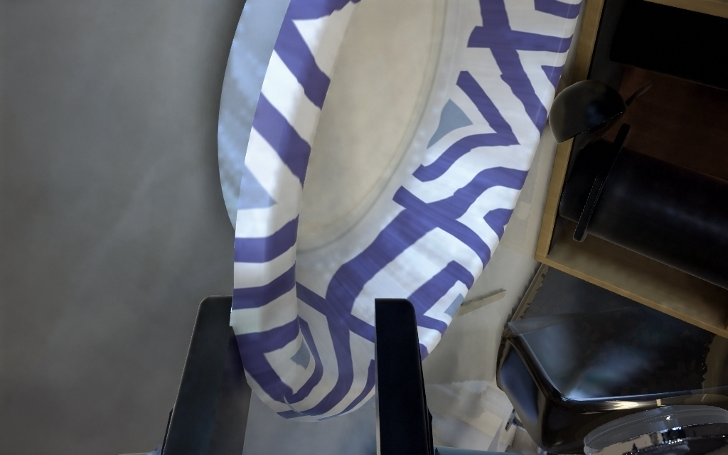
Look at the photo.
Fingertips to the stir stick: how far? 28.1 cm
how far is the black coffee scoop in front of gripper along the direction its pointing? 22.2 cm
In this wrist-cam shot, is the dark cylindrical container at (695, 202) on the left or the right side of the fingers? Right
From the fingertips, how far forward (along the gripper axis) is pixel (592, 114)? 21.6 cm
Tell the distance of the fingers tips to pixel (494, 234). 10.8 cm
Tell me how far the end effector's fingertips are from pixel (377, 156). 8.4 cm
